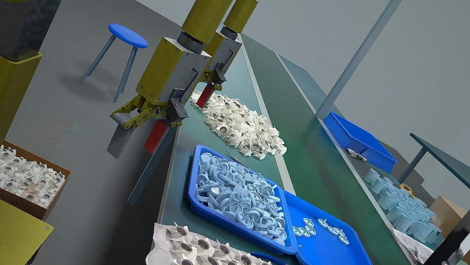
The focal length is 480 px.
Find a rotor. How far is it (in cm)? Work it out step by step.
Pixel: (178, 236)
Endpoints: (168, 229), (192, 238)
Span in pixels = √((192 − 168)² + (238 − 229)²) = 26 px
Real span ≈ 4.5 cm
Depth = focal length × real span / span in pixels = 480 × 4.5 / 26 = 83.1 cm
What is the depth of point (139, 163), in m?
2.761
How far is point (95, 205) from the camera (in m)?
2.156
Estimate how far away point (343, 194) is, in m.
1.667
